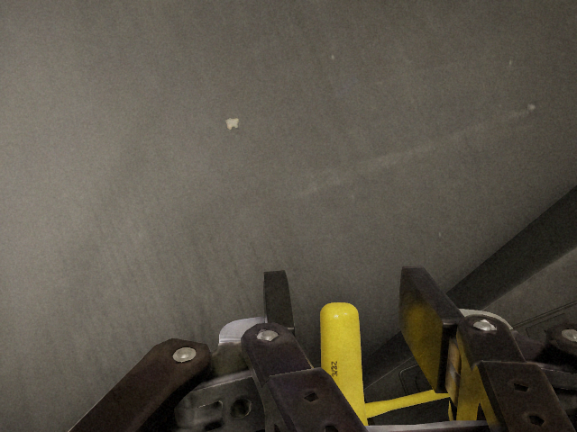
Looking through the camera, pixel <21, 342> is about 17.4 centimetres away.
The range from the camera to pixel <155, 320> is 18.6 centimetres.
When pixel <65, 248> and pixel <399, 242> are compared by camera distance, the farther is pixel <399, 242>.
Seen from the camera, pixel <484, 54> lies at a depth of 24.9 centimetres.
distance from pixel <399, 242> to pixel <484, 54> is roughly 10.4 centimetres
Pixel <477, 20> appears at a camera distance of 25.2 centimetres.
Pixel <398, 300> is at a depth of 21.3 centimetres.
